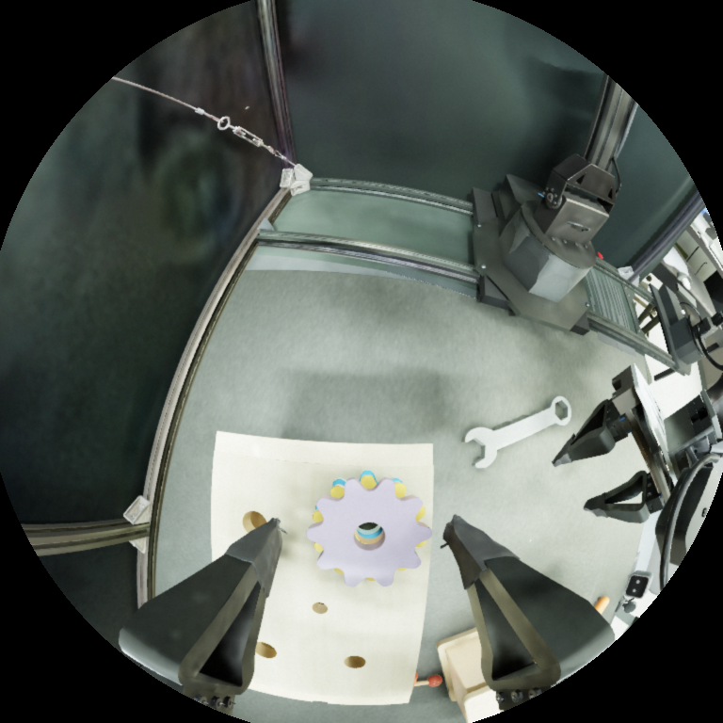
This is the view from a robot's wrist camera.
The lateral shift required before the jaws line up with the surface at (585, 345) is 34.6cm to the right.
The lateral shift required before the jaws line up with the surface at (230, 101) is 16.8cm to the left.
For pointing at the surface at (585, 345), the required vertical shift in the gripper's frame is up.
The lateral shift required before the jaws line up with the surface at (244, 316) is 15.3cm to the left.
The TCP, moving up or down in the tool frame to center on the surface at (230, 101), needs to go 34.5cm up.
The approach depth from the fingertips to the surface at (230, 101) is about 22.4cm.
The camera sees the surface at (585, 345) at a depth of 30.0cm.
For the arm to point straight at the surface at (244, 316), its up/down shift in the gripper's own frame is 4.3cm up.
